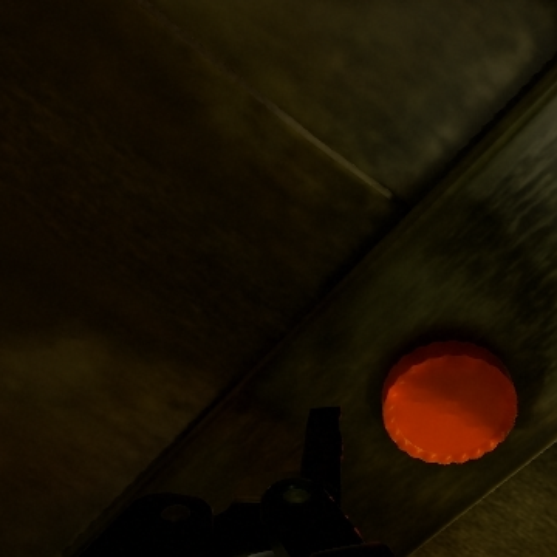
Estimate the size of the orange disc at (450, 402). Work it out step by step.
Real size ~ 3.2 cm
Edges: (382, 402), (518, 402)
Apparent size = 518 - 382 = 136 px
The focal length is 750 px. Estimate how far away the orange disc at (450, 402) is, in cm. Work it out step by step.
Depth = focal length * real size / apparent size = 750 * 3.2 / 136 = 17.6 cm
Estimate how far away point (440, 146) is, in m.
0.160
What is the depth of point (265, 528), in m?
0.114
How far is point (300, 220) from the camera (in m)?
0.167
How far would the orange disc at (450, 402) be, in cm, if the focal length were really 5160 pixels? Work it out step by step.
Depth = focal length * real size / apparent size = 5160 * 3.2 / 136 = 121.4 cm
